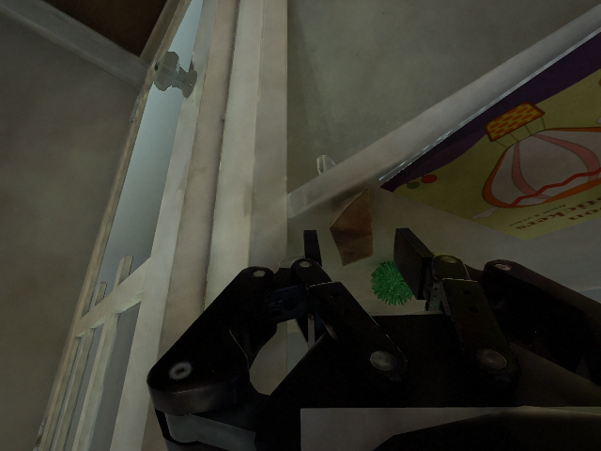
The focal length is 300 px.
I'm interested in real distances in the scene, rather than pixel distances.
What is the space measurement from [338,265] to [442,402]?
0.207 m

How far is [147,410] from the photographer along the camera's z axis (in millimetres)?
146

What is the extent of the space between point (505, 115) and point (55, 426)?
1.980 feet

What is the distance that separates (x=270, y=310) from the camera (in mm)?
120

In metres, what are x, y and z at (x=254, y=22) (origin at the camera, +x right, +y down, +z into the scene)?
(-0.040, -0.177, 0.263)

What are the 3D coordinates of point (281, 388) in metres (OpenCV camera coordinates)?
(-0.005, 0.040, 0.073)

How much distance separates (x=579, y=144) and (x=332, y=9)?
0.317m

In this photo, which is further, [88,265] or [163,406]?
[88,265]

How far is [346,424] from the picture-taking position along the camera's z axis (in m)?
0.060

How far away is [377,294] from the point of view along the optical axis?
0.838 ft

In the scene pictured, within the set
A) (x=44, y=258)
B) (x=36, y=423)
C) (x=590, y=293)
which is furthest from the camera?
(x=44, y=258)

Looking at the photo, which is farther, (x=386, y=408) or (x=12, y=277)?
(x=12, y=277)

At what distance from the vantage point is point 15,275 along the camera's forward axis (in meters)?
0.515

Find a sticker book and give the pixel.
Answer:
[525,166]

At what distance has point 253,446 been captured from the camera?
7.0cm

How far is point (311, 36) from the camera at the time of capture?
0.372 meters

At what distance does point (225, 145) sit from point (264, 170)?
5.8cm

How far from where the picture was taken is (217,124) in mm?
237
